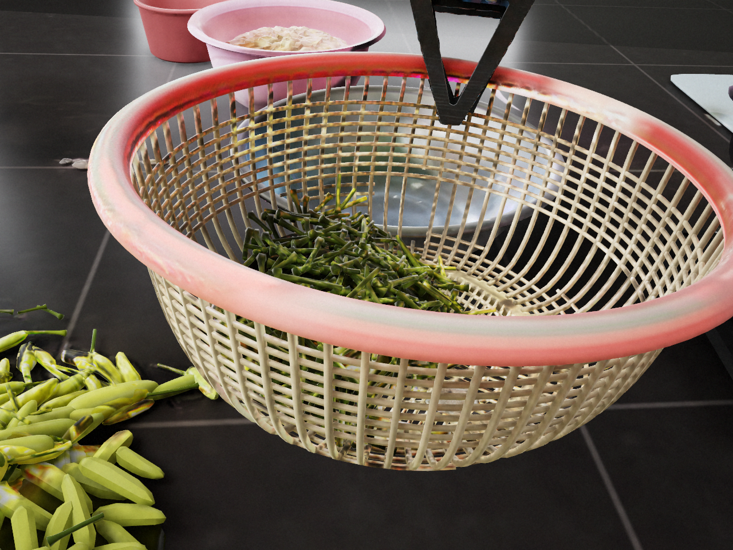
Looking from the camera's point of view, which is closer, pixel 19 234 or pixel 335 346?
pixel 335 346

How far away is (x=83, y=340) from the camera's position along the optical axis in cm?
45.5

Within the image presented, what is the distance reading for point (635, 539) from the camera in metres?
0.35

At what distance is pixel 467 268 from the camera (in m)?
0.36

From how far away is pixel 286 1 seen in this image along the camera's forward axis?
2.761ft

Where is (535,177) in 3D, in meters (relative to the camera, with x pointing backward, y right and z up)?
(-0.556, 0.141, 0.081)

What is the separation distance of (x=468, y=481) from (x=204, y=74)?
0.844 ft

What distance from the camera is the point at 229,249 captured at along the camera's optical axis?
1.066 feet

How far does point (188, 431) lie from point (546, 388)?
0.26 metres

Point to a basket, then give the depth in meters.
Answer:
[293,307], 0.160 meters

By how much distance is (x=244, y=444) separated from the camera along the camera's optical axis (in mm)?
391

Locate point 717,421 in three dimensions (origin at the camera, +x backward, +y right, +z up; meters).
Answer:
(-0.424, 0.223, -0.093)

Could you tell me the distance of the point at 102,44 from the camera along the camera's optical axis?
0.95 m

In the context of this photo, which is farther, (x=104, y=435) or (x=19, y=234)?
(x=19, y=234)

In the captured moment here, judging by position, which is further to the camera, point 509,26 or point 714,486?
point 714,486

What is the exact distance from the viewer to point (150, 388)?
1.340ft

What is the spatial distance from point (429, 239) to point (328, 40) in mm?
483

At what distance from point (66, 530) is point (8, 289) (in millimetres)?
265
